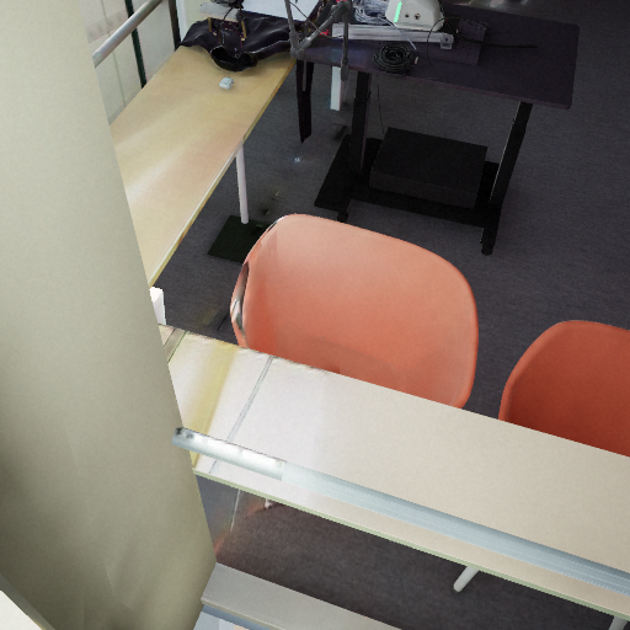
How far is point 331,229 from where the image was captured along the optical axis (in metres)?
2.072

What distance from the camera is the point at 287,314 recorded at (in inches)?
89.45

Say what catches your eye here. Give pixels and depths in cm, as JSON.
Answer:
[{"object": "coiled black cable", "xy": [395, 65], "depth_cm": 241.3}]

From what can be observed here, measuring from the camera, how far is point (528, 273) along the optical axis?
116.32 inches

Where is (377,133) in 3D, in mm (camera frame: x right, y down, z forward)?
(324, -945, 3556)

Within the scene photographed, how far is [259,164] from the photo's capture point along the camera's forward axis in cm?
336.9

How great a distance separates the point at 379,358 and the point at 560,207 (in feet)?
4.921

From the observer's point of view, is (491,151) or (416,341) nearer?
(416,341)

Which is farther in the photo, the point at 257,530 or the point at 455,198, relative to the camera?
the point at 455,198

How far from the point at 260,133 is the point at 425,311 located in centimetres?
180.8

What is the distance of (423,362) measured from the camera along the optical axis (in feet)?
7.093

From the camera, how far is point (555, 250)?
120.07 inches

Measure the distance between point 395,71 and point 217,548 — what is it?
174.5cm

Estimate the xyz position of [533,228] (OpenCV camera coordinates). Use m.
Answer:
(1.004, -0.399, 3.137)

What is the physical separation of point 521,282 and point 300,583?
157.0cm

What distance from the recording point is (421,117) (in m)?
3.657

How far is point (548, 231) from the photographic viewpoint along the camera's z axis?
3124 mm

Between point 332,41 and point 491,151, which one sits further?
point 491,151
